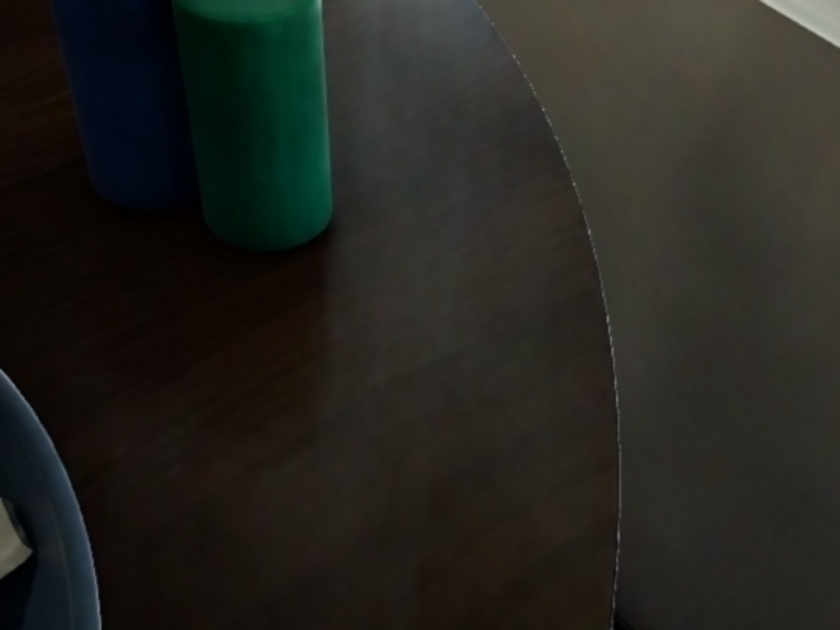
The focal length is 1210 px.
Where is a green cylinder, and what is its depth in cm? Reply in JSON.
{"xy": [244, 95], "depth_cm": 24.2}
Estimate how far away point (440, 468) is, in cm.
23.4
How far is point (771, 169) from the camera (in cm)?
84.4
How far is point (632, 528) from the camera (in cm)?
120.9
